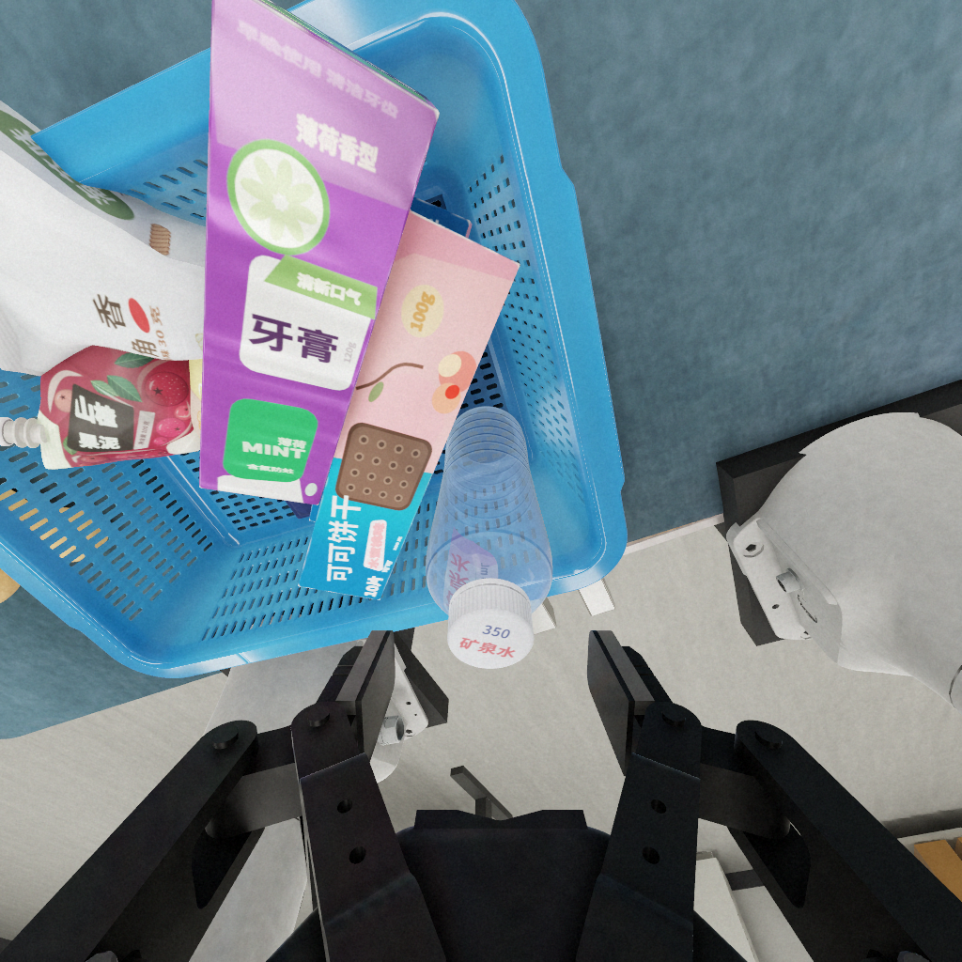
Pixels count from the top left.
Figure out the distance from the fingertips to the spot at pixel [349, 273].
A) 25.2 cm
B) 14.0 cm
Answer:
B)
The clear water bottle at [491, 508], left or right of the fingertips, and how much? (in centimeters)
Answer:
0.1 cm to the right
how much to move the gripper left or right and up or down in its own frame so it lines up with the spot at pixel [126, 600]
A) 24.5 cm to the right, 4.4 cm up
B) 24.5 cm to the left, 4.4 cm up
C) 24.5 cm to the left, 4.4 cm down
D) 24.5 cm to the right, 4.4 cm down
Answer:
C)
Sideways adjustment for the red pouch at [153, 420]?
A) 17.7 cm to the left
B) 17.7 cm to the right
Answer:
A)
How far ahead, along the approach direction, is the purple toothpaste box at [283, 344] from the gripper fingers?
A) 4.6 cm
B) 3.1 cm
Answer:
B)
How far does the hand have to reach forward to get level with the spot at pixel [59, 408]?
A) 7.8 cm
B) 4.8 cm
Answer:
A)
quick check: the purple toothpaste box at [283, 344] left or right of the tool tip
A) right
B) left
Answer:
B)
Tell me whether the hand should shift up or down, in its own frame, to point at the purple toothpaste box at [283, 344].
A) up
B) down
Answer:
A)
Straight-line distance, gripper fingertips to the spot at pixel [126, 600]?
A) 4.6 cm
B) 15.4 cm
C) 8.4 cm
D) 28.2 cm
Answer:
D)
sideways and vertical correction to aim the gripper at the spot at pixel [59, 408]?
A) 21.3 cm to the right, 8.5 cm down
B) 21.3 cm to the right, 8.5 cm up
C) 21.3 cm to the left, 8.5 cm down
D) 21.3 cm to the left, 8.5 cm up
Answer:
D)
